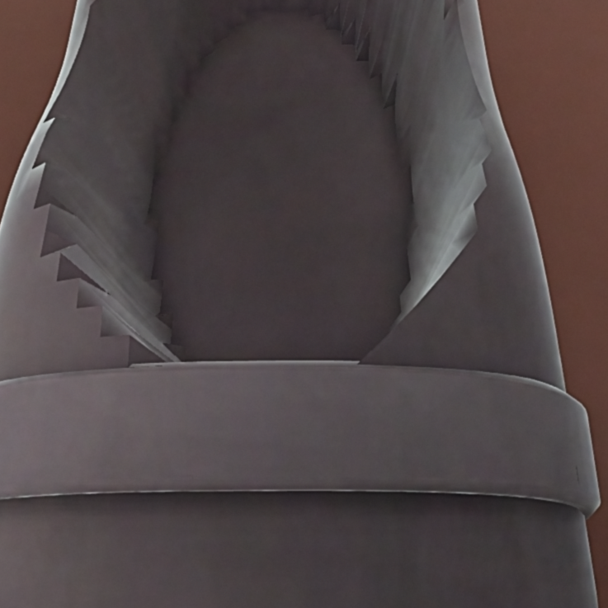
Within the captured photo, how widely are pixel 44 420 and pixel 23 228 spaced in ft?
0.069

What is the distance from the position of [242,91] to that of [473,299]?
7.8cm

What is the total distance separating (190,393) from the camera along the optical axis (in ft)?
0.214

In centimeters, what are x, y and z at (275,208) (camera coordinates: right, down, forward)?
(-0.5, -1.6, 12.1)

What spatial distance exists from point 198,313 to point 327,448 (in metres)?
0.055

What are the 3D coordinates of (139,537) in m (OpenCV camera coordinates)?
(-0.015, 0.022, 0.067)

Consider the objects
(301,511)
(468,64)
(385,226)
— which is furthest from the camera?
(385,226)

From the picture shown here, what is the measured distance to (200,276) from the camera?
0.116 meters

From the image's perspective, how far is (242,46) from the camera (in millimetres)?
136

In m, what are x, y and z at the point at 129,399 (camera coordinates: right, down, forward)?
(-0.016, 0.009, 0.066)

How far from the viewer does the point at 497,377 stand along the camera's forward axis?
0.069 metres

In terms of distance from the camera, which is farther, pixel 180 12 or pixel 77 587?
pixel 180 12

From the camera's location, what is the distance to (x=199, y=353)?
111mm

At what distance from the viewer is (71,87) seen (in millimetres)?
93

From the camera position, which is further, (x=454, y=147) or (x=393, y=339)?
(x=454, y=147)

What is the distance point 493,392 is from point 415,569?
19mm

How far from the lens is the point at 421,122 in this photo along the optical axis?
4.55 inches

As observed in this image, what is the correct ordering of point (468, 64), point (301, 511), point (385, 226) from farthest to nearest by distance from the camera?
point (385, 226)
point (468, 64)
point (301, 511)

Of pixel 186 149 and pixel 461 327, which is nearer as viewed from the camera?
pixel 461 327

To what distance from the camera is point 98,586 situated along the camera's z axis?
0.067m

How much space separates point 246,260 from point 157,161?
0.025 m

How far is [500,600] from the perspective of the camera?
0.068 meters
